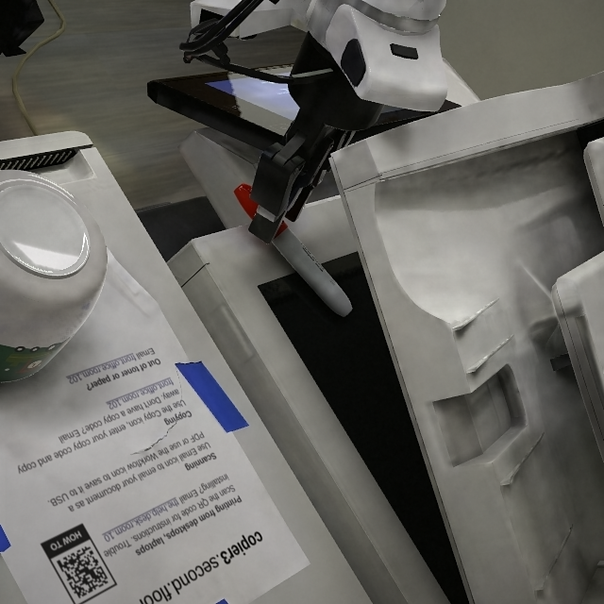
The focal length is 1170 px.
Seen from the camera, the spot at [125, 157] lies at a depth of 244 cm.
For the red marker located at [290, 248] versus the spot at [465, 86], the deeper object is the spot at [465, 86].
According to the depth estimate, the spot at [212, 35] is 69 cm from the camera.
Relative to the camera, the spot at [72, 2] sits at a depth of 259 cm.
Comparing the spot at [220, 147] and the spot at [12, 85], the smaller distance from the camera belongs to the spot at [220, 147].
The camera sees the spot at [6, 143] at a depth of 87 cm.
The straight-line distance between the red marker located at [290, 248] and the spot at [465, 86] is 50 cm.
